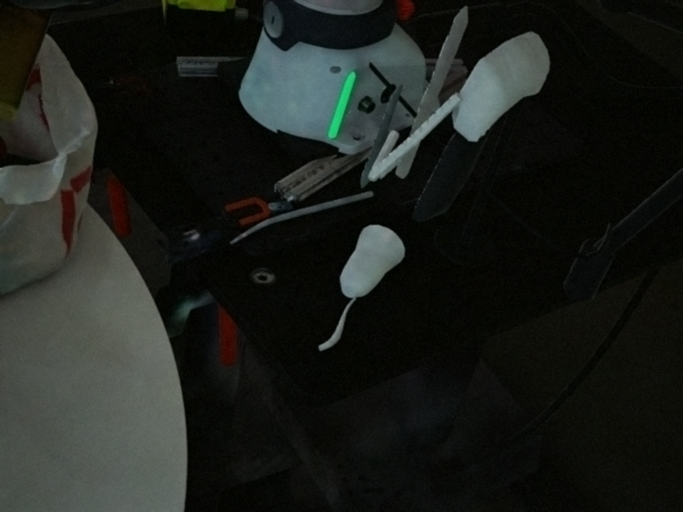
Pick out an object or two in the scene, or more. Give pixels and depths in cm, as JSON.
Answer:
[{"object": "white rounded block", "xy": [489, 101], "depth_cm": 90.4}, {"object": "white pear-shaped gadget", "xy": [357, 276], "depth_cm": 99.8}, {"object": "washer", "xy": [269, 274], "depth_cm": 102.3}]

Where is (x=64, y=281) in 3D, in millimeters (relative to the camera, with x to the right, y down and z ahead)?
(-245, 22, 971)

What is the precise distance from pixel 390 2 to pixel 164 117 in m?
0.259

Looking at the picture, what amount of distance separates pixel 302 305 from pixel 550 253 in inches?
11.06

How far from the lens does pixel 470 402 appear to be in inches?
71.55

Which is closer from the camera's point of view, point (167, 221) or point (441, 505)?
point (167, 221)

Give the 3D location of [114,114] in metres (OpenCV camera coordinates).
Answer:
(-0.240, -0.150, 1.159)

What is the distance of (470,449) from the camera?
1.744 meters

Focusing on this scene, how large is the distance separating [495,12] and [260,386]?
84.7cm

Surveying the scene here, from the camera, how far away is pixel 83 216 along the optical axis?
3.403 ft

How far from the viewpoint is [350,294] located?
1002mm

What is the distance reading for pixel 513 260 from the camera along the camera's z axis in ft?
3.633

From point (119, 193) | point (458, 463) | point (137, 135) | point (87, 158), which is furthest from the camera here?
point (458, 463)

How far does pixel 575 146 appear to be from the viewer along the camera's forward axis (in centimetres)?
124.9

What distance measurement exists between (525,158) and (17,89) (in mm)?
588

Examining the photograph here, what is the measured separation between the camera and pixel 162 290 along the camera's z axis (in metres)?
1.033

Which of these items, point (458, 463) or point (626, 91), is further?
point (458, 463)

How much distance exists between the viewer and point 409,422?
168.0 cm
